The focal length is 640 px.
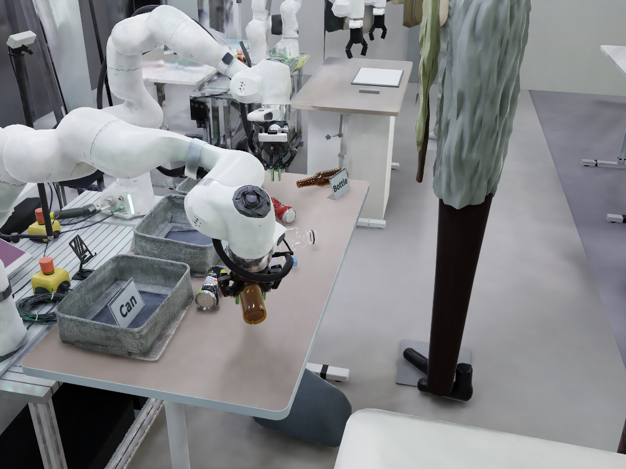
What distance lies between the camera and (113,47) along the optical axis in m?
2.020

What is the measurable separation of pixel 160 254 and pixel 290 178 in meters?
0.746

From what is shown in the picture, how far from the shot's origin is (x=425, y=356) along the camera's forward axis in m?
2.781

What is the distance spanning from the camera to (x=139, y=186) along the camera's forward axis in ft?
7.452

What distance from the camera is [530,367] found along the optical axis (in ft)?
9.004

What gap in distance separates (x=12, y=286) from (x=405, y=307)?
181.9cm

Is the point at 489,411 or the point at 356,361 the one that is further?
the point at 356,361

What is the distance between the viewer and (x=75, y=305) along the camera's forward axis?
1.508 m

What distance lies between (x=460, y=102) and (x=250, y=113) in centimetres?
61.3

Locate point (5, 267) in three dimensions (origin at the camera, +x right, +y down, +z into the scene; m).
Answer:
(-0.905, 0.096, 1.895)

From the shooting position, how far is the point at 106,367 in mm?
1385

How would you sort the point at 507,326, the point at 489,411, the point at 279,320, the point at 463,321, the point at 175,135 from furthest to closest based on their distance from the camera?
the point at 507,326 > the point at 489,411 > the point at 463,321 > the point at 279,320 > the point at 175,135

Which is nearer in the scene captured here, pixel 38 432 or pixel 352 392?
pixel 38 432

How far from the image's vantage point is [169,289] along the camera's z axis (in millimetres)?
1638

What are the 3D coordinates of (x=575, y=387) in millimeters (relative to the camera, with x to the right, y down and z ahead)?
(1077, 628, 2636)

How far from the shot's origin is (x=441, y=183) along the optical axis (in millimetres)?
2096

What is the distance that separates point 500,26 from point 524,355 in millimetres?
1587
